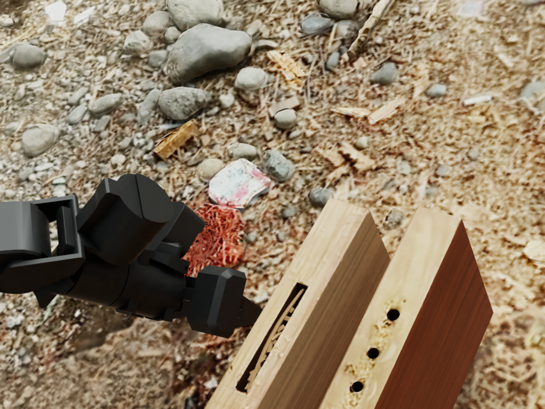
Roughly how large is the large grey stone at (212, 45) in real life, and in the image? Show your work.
Real span ~ 12.3 cm
Opposite edges: (166, 61), (249, 34)
Span in pixels = sqrt((249 - 166)**2 + (61 - 34)**2) = 87 px
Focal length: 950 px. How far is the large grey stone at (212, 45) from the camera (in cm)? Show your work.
Depth = focal length * real span / span in pixels = 950 * 12.3 / 87 = 134.3 cm
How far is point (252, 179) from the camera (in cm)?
117.2
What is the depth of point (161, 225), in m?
0.811
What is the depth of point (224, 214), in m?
1.151
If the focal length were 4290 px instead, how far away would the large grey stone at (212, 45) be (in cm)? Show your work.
Depth = focal length * real span / span in pixels = 4290 * 12.3 / 87 = 606.5 cm
